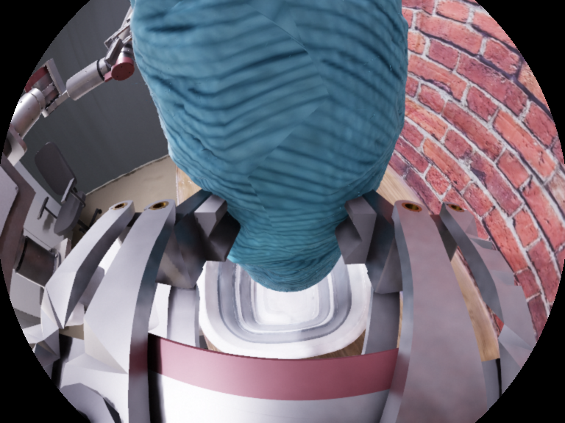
Hey, which is nearer the camera, point (x=411, y=67) or point (x=330, y=62)? Tell me briefly.
Answer: The nearer one is point (x=330, y=62).
Work out how much farther point (x=251, y=294) lies from the camera than point (x=313, y=139) does. Report lengths in mm. Tell me briefly.
Answer: 356 millimetres more distance.
Need depth of point (x=251, y=313) from the camera. Report lengths in mm. Tell me briefly.
Answer: It's roughly 367 millimetres from the lens.
Camera-to-point (x=223, y=295) range in mm? Tell me briefly.
Answer: Around 284 millimetres.
does the camera sit more than 31 millimetres from point (x=196, y=120)
Answer: yes
what's the real distance point (x=196, y=120) to point (x=313, y=139)
Report lengths in mm. Tell me briefly.
Answer: 29 millimetres
